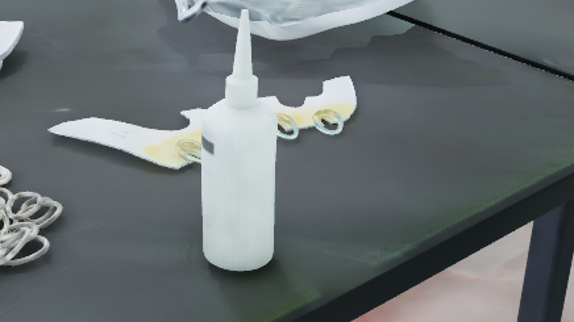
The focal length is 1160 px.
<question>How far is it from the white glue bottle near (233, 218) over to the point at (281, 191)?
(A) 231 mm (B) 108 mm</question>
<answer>B</answer>
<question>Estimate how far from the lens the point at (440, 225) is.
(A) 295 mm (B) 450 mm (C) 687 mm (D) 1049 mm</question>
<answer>C</answer>
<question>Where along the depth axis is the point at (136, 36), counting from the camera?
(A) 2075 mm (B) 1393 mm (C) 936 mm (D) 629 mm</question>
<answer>C</answer>
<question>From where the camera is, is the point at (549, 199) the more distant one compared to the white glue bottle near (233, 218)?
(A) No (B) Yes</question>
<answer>B</answer>
